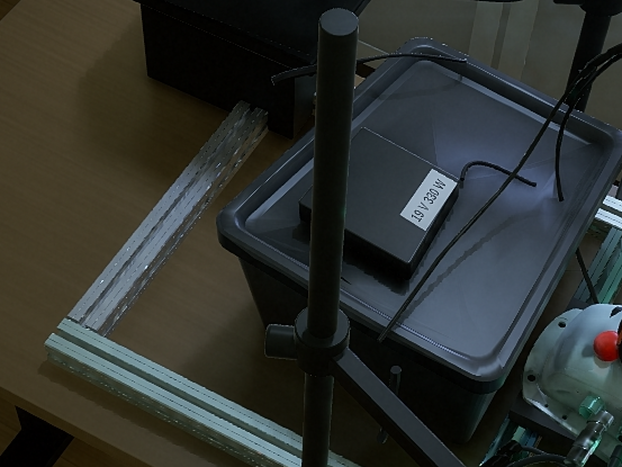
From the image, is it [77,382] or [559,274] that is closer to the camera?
[559,274]

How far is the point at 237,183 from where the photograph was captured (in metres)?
1.75

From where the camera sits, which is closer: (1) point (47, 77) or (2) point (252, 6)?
(2) point (252, 6)

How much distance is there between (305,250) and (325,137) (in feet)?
1.62

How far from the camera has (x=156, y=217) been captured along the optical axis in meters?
1.67

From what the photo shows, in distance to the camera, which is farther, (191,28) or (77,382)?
(191,28)

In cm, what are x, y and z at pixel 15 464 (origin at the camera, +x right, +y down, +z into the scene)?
(-49.1, 38.3, 238.5)

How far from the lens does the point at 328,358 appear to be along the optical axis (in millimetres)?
1174

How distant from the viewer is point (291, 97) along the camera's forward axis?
1728 millimetres

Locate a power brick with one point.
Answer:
(389, 205)

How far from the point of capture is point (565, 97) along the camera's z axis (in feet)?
4.65

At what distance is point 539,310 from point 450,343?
100 mm

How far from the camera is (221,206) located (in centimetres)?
172.7

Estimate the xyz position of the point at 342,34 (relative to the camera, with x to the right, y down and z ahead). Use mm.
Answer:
(20, -123, 894)

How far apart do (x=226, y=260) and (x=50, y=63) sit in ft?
1.28

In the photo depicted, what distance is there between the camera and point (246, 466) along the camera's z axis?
1517 millimetres

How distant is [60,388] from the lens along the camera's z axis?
1.57 meters

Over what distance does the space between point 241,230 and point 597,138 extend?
408mm
